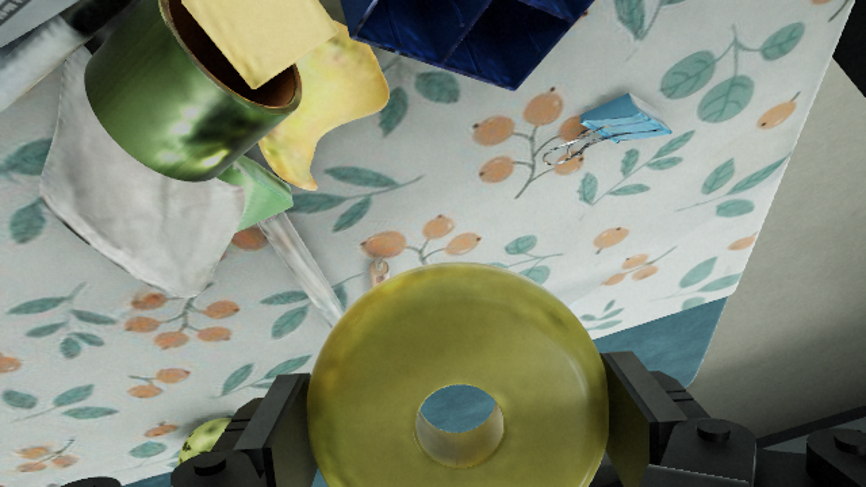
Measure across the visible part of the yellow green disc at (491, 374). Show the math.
Actual span ≈ 6.1 cm
Opposite edges: (311, 374), (605, 374)
Span in the image = 605 − 311 = 294 px
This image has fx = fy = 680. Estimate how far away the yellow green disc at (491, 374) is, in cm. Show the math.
Distance = focal length × actual span / span in the image = 680 × 6.1 / 294 = 14.1 cm
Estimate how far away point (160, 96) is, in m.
0.205
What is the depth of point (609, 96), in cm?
33.6
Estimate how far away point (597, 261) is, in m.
0.483
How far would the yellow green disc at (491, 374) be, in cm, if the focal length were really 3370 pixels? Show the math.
Distance = focal length × actual span / span in the image = 3370 × 6.1 / 294 = 69.9 cm
